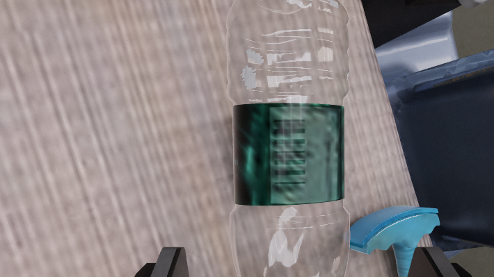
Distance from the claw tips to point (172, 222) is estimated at 96 mm.
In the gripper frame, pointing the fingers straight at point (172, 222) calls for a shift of 66 mm left and 32 mm down.
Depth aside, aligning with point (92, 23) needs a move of 107 mm left and 73 mm up.
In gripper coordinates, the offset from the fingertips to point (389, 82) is 152 mm right, 22 mm down and 347 mm forward.
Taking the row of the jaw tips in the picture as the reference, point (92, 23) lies above it.
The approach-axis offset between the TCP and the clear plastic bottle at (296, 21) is 65 mm.
